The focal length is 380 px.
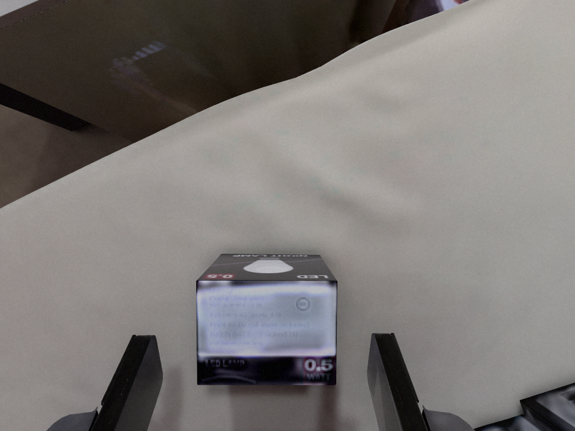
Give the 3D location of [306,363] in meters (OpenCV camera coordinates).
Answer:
(0.007, 0.053, 0.135)

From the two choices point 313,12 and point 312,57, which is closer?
point 313,12

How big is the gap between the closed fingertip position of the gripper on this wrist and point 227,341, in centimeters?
1.3

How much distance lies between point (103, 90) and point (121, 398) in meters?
0.686

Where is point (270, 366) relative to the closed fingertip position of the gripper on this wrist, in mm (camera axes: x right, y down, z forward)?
(2, 10, 2)

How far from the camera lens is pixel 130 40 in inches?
21.75

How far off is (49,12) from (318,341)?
51.3 cm

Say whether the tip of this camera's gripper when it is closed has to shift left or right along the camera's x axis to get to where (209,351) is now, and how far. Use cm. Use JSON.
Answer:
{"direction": "left", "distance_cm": 2.0}

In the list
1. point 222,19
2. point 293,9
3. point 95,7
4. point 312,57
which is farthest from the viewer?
point 312,57

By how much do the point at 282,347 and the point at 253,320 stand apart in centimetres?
1.4

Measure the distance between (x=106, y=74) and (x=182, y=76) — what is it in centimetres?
14.4

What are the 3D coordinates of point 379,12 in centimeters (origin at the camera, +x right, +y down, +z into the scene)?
(17.8, -39.6, 74.2)

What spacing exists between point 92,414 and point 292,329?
2.56 inches

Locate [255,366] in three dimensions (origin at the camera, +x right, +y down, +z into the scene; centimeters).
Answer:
(-1.2, 5.4, 13.4)

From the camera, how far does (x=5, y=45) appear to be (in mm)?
468

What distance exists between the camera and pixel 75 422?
0.095m

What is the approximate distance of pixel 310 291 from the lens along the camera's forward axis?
133 millimetres

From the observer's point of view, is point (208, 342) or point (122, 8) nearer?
point (208, 342)

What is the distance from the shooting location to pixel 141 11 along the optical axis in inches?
19.76

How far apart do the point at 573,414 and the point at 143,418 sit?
17.8 centimetres

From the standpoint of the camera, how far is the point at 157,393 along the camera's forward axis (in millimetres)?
124

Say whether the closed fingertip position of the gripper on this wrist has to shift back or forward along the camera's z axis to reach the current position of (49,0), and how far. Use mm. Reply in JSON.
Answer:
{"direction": "forward", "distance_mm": 294}

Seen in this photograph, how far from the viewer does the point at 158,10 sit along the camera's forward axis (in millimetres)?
512

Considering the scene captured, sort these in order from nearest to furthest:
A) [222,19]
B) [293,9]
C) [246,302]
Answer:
[246,302]
[222,19]
[293,9]

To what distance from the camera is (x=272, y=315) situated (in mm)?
134

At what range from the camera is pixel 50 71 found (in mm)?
553

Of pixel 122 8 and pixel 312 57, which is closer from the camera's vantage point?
pixel 122 8
